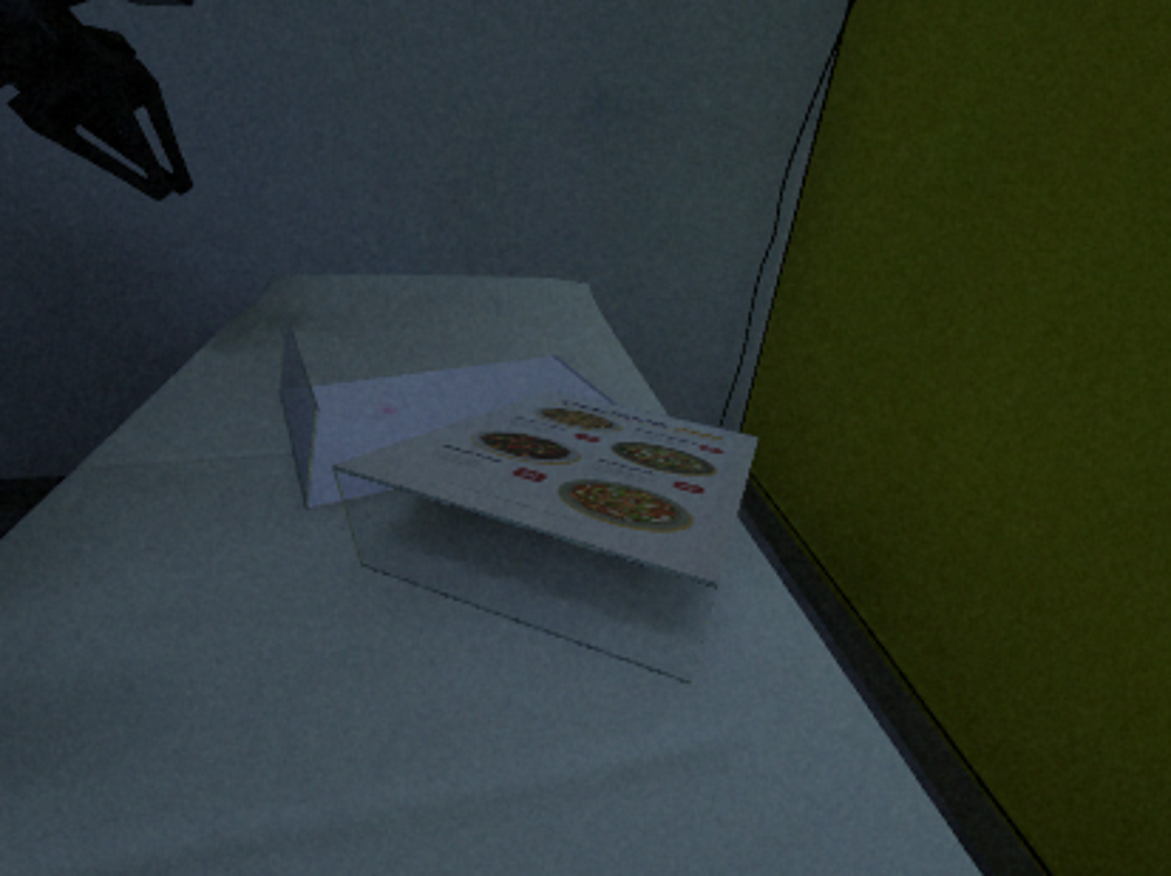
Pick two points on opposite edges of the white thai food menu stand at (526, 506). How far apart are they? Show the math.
True size ≈ 20.7 cm
Opposite edges: (352, 459), (725, 561)
Size in the image = sqrt((725 - 352)^2 + (561 - 459)^2) = 387 px
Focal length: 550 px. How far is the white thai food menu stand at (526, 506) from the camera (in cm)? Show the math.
Distance = focal length * true size / size in the image = 550 * 20.7 / 387 = 29.4 cm
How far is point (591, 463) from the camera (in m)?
0.362
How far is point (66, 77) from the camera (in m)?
0.372
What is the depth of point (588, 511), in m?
0.289
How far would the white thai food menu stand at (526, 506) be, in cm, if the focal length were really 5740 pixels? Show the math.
Distance = focal length * true size / size in the image = 5740 * 20.7 / 387 = 307.0 cm
